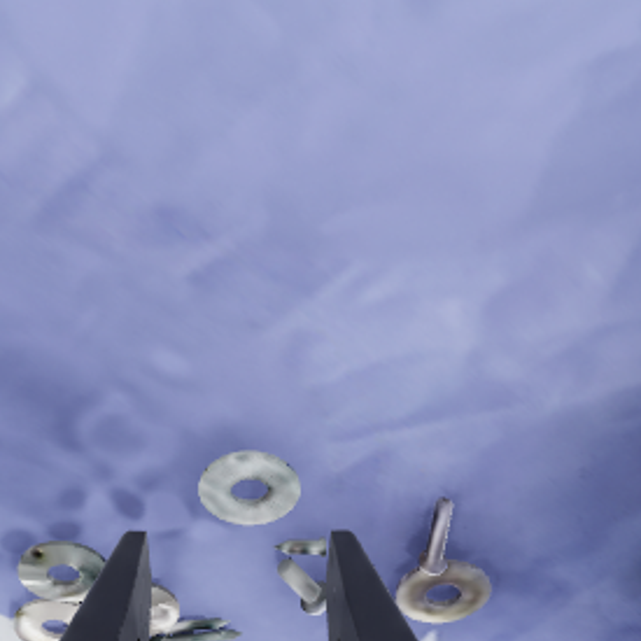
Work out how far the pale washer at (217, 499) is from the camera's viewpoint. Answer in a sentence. I'd say 14.2 cm.
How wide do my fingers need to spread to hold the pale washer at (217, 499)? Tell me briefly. Looks like 1.7 cm.
